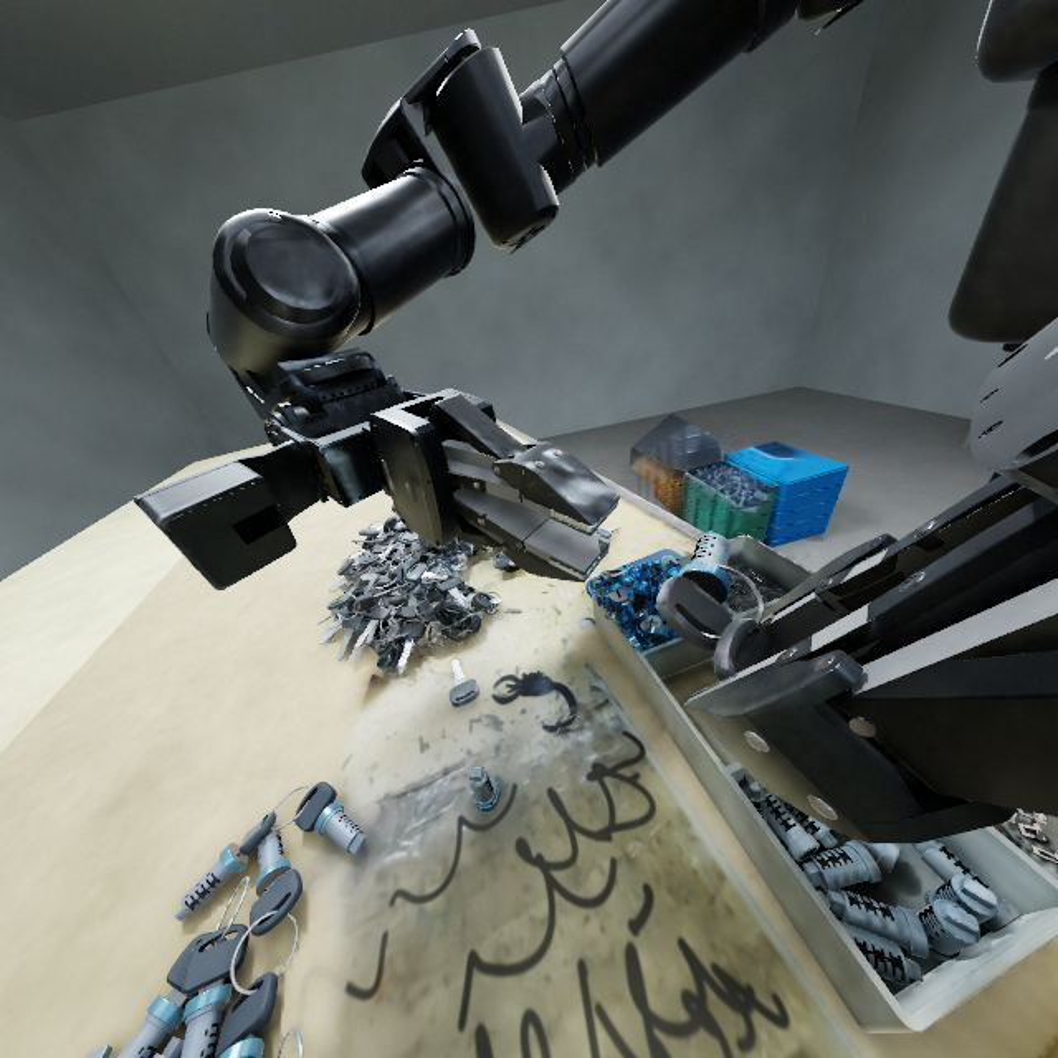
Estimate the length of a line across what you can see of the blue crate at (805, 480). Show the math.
Physical span ≈ 48.0 cm
Edge pixels: (781, 443), (808, 537)
Span in the image = √((808 - 781)² + (537 - 443)²) = 98 px
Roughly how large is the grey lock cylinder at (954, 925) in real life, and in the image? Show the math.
Physical span ≈ 2.2 cm
Edge pixels: (927, 935), (975, 918)
Span in the image = √((975 - 927)² + (935 - 918)²) = 51 px
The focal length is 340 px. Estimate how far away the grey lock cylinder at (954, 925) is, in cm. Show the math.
Depth = focal length · physical span / span in the image = 340 · 2.2 / 51 = 14.7 cm
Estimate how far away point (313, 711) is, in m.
0.313
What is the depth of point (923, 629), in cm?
5.7
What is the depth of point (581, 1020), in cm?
15.2
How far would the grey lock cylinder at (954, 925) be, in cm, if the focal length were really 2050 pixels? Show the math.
Depth = focal length · physical span / span in the image = 2050 · 2.2 / 51 = 88.4 cm
